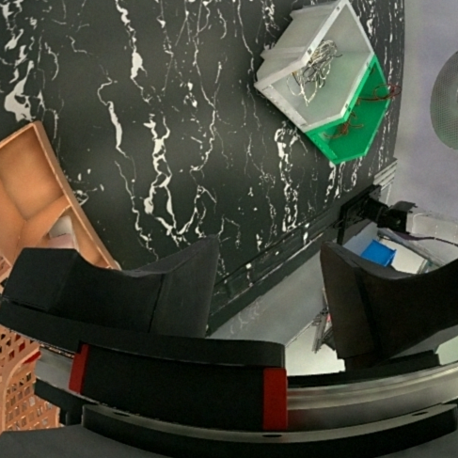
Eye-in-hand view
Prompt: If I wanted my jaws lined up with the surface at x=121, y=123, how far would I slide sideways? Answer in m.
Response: left by 0.148

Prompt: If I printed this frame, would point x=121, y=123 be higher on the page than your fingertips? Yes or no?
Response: Yes.

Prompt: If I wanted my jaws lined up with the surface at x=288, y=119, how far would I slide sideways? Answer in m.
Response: right by 0.032

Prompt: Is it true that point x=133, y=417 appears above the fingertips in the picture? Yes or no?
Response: No.

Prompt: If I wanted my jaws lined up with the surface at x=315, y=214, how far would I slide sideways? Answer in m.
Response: right by 0.108

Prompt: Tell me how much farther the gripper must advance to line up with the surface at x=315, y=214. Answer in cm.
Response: 27.2

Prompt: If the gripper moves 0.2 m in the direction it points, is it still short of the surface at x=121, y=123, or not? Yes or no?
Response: No.

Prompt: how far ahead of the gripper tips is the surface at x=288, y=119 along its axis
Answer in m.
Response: 0.269

